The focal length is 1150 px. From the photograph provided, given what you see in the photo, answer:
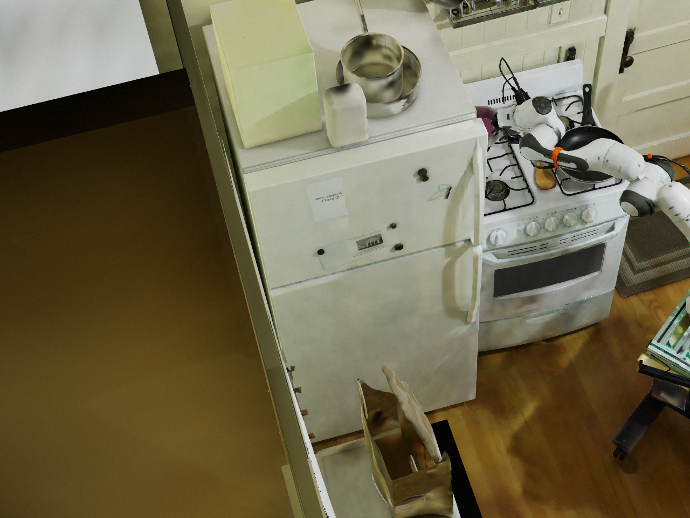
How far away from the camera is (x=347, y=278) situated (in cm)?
378.0

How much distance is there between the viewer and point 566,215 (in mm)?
4159

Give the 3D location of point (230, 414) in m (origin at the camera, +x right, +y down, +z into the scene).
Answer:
(-0.304, 0.414, 3.076)

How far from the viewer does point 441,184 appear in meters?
3.523

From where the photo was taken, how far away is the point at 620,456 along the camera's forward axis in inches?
177.92

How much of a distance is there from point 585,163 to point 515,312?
955 millimetres

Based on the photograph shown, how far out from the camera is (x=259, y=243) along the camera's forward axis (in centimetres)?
351.8

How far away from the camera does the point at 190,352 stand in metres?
2.776

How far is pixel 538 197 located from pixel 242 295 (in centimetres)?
181.6

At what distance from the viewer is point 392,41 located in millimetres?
3428

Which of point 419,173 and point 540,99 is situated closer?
point 419,173

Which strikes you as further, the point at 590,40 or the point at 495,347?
the point at 495,347

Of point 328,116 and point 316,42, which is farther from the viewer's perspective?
point 316,42

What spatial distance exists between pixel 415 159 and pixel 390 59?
0.338 m

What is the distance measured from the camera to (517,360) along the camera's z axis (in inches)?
190.64

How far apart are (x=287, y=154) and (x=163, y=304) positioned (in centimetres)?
93.7

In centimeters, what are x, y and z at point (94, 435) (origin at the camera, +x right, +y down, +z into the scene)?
(-64.8, 45.4, 297.3)
